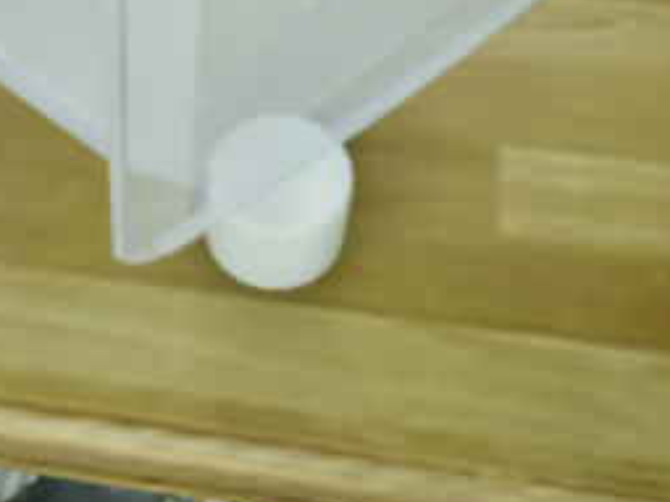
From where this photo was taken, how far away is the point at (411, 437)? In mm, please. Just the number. 247
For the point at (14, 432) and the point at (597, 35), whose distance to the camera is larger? point at (597, 35)
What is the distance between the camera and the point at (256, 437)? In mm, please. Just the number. 242
